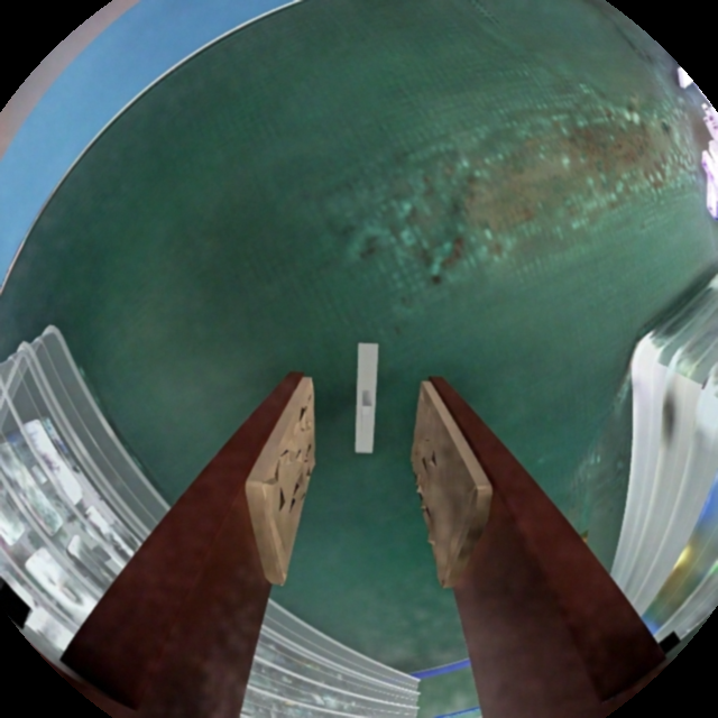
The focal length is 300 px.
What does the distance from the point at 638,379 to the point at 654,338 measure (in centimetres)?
1.8

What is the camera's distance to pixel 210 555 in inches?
0.80

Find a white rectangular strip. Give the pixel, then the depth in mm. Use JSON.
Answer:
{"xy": [369, 349], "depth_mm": 79}

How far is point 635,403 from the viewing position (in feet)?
0.279

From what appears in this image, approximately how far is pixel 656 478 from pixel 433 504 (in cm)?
12.4

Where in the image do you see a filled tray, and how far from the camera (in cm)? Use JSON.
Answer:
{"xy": [68, 447], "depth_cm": 6.6}

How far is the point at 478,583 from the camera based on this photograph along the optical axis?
2.9 cm

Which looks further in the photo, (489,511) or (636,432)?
(636,432)

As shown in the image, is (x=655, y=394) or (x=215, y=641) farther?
(x=655, y=394)

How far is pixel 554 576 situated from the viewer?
1.7 centimetres

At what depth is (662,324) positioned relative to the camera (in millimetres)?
76

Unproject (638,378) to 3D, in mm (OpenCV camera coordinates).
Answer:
(110, 8, 81)

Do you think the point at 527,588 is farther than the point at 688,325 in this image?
No

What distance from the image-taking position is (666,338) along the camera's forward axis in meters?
0.072

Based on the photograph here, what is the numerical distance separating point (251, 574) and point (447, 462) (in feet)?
0.105

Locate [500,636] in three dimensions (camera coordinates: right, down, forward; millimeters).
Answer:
(15, 30, 20)

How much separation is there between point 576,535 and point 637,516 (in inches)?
6.48

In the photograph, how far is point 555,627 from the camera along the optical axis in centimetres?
1.3

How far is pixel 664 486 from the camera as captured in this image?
0.240 ft
